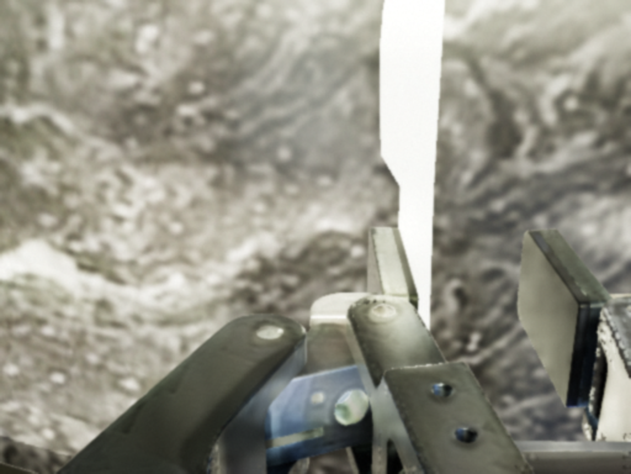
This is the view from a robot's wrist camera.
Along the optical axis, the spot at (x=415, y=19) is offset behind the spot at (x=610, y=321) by 0.07 m.
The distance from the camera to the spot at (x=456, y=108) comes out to 0.20 m.
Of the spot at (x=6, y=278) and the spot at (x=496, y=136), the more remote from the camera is the spot at (x=6, y=278).
